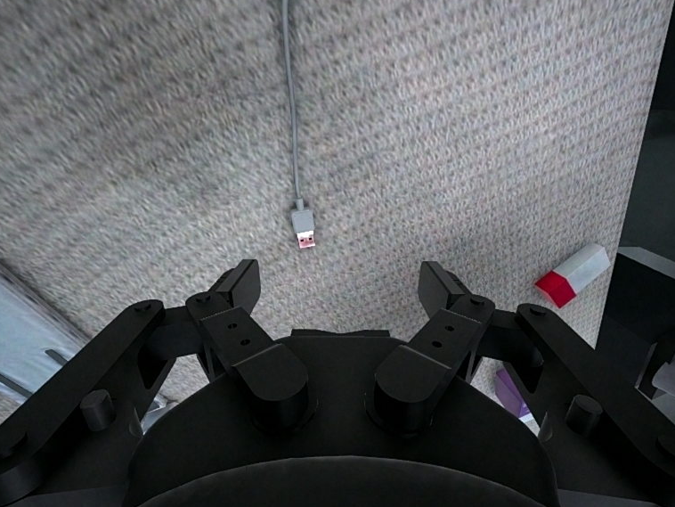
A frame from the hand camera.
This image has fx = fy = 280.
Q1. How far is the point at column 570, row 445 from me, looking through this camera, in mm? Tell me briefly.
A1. About 61 millimetres from the camera.

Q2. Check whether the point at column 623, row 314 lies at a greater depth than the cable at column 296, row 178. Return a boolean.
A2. true

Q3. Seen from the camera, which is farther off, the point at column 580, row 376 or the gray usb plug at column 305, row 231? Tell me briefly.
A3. The gray usb plug at column 305, row 231 is further.

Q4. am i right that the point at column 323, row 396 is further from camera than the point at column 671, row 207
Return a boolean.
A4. false

